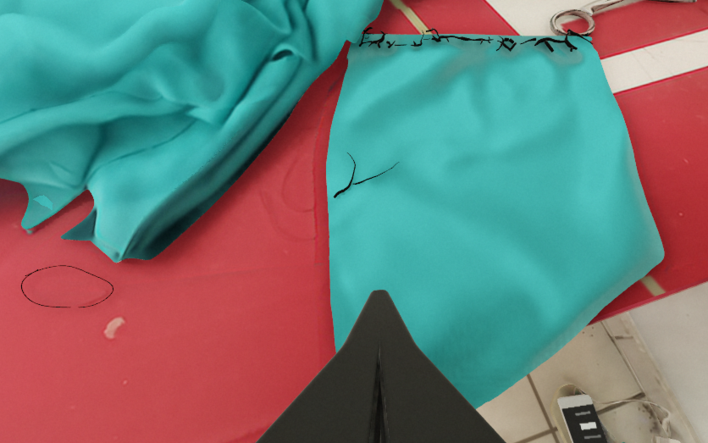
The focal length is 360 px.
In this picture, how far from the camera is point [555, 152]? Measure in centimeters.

approx. 16.6 cm

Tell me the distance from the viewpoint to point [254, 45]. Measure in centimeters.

approx. 17.1 cm

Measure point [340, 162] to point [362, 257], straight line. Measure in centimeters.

approx. 4.8 cm

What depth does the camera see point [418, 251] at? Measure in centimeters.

approx. 15.4 cm

